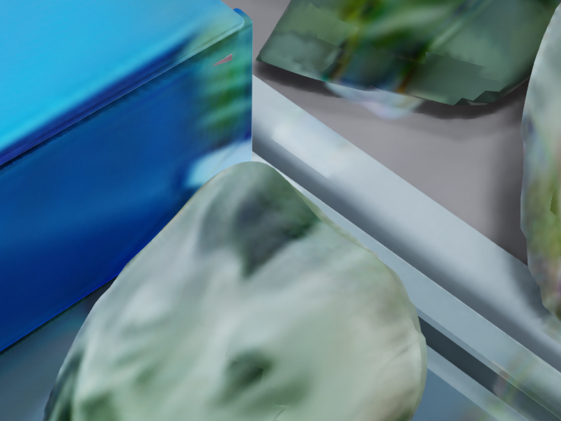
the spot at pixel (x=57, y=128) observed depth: 4 ft.
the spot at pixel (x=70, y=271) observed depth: 5 ft.
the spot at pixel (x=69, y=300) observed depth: 5 ft.
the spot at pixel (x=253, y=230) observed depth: 4 ft.
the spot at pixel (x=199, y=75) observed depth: 5 ft.
